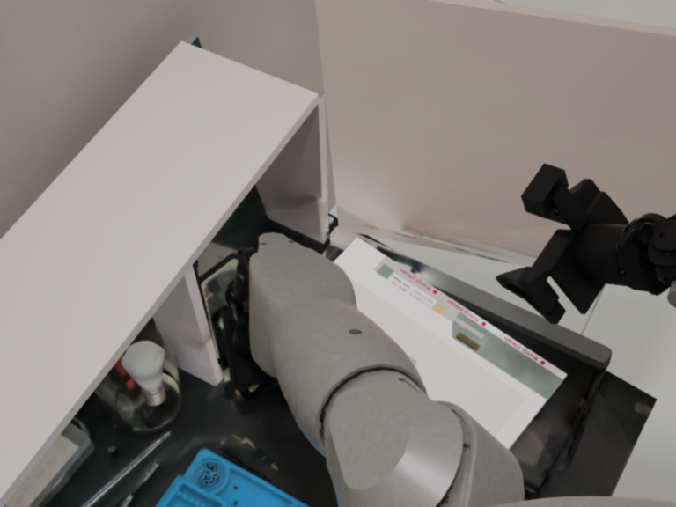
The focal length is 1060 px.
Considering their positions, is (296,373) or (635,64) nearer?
(296,373)

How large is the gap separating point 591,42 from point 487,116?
0.527 ft

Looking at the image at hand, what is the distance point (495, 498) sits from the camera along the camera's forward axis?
0.67m

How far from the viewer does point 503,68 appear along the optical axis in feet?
3.57

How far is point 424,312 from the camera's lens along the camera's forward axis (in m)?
1.29

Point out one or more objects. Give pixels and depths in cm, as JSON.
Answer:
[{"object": "white light bulb", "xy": [147, 373], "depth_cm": 124.9}]

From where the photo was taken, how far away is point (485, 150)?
1201 millimetres

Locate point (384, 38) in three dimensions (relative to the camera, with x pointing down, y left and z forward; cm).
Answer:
(-22.5, -4.8, 110.2)

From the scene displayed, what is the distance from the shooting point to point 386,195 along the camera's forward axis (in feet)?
4.33

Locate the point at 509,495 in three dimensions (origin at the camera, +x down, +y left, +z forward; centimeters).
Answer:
(15.7, -11.1, 68.6)

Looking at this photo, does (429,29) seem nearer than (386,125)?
Yes

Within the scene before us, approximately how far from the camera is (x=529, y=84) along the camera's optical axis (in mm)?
1098

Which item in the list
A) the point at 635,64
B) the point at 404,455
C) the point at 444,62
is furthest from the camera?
the point at 444,62

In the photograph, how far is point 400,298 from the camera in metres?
1.30

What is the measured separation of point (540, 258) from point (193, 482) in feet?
1.58

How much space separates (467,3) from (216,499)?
0.61m

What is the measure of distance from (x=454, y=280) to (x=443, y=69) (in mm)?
306

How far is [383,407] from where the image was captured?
720 mm
